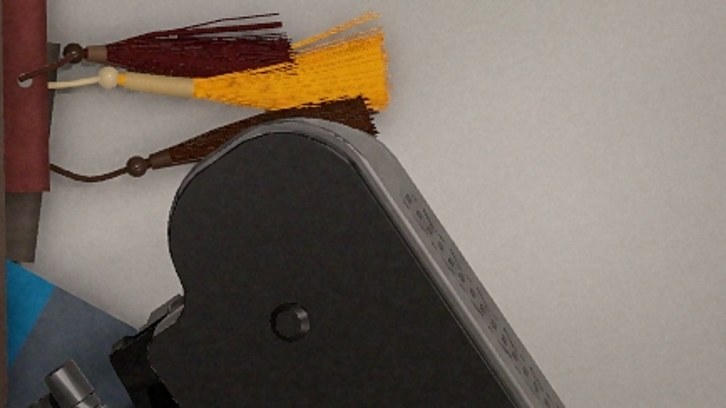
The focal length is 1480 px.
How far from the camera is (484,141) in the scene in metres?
0.49

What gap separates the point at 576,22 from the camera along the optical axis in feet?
1.65

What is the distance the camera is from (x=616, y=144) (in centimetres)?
50.1

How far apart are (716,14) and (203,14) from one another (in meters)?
0.17

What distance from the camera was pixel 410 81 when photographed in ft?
1.61

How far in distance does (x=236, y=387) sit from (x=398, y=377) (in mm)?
25

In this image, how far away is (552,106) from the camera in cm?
49.9

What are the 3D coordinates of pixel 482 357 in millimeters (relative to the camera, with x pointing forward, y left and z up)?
(214, -17, -22)

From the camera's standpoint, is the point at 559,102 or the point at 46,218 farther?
the point at 559,102

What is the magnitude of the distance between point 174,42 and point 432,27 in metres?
0.09

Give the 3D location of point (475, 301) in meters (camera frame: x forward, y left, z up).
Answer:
(0.233, -0.018, -0.015)

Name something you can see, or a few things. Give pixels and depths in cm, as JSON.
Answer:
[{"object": "red bookmark", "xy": [22, 104], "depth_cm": 45.8}]

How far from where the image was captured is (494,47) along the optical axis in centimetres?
49.7

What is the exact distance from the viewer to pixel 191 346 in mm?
222

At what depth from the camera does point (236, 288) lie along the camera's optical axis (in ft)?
0.72

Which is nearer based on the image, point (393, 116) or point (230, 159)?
point (230, 159)

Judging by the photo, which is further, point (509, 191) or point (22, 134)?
point (509, 191)
